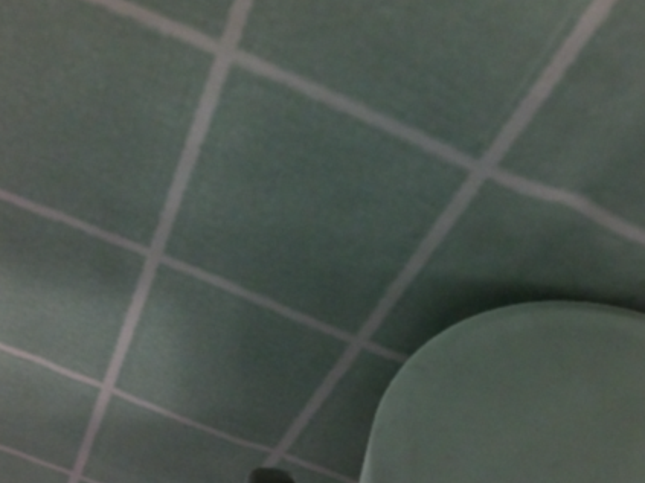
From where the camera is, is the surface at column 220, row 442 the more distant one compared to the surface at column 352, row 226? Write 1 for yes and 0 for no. 1
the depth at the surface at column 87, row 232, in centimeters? 15.8 centimetres
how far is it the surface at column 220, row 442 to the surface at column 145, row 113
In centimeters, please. 8.9 centimetres
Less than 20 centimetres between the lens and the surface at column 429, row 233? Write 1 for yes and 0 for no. 1
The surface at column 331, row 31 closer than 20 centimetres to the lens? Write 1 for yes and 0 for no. 1
